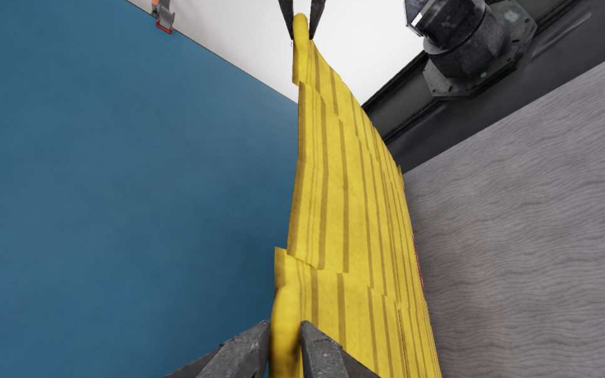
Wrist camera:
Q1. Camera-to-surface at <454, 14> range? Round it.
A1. 56 centimeters

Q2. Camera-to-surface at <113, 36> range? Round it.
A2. 59 centimeters

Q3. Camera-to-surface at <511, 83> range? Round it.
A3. 57 centimeters

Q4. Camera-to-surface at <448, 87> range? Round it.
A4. 64 centimeters

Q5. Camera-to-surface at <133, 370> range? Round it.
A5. 35 centimeters

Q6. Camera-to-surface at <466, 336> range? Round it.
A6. 39 centimeters

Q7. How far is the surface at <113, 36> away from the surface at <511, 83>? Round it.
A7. 77 centimeters

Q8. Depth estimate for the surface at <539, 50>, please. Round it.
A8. 55 centimeters

